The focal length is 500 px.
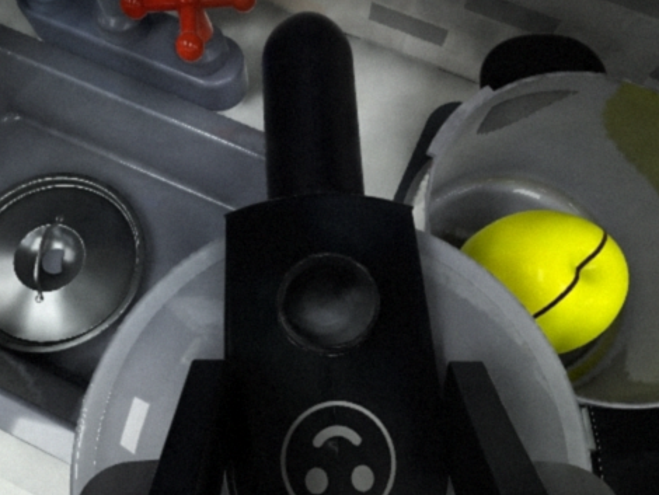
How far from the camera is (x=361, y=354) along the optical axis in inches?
4.57

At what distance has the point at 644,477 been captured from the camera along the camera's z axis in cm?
15.6

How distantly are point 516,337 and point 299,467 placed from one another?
67mm

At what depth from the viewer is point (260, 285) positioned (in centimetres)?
12.2

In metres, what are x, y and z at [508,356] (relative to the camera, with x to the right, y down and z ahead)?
(0.046, 0.028, 0.130)

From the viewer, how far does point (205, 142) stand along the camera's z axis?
0.275m

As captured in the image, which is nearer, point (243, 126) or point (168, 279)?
point (168, 279)

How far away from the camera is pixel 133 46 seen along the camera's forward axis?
0.851ft

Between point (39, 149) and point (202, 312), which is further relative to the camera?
point (39, 149)

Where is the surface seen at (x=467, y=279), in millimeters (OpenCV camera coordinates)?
(38, 9, 139)

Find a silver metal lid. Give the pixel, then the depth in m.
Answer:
(86, 285), 0.308 m

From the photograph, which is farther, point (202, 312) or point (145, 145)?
point (145, 145)

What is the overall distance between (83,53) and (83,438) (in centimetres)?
23.3

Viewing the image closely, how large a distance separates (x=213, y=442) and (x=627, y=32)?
9.51 inches

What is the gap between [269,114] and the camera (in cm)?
15.1

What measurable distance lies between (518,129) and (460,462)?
17.0 cm

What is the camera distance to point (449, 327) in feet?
0.424

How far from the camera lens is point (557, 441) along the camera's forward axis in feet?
0.416
